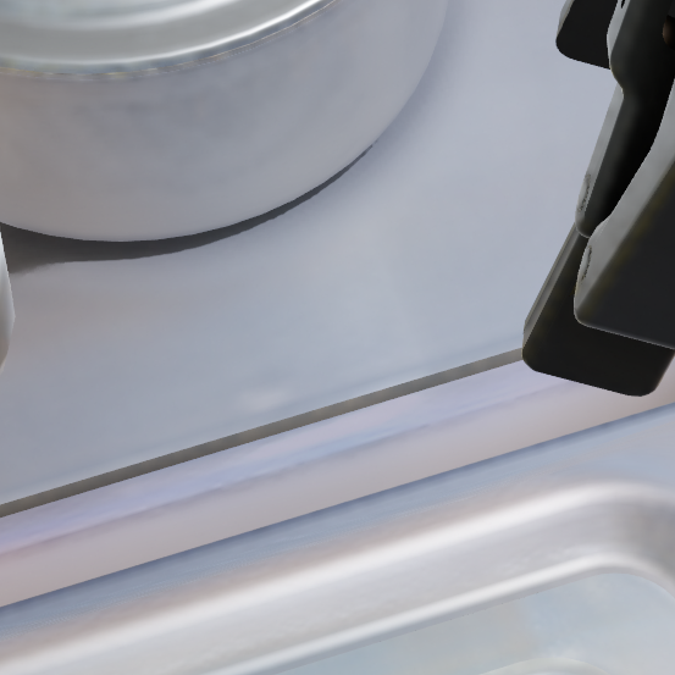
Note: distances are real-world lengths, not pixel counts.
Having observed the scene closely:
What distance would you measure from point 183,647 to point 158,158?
119 millimetres

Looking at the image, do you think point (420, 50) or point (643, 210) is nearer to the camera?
point (643, 210)

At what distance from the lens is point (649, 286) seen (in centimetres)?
49.9

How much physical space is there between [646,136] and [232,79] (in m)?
0.378

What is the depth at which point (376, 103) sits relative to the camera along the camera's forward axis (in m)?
0.937

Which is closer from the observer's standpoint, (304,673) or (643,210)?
(643,210)

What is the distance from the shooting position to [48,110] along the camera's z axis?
892mm

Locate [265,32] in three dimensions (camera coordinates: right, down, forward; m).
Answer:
(-0.017, -0.071, 0.870)

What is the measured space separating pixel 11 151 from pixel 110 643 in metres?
0.123

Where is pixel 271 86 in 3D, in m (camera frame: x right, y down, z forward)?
(-0.016, -0.061, 0.898)

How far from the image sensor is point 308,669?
35.18 inches

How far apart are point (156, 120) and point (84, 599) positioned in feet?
0.384

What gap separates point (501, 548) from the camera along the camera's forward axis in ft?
2.964

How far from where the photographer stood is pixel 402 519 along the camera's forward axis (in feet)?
2.969

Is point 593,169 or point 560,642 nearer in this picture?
point 593,169

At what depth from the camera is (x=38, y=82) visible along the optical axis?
34.75 inches

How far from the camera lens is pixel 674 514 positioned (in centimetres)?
90.4
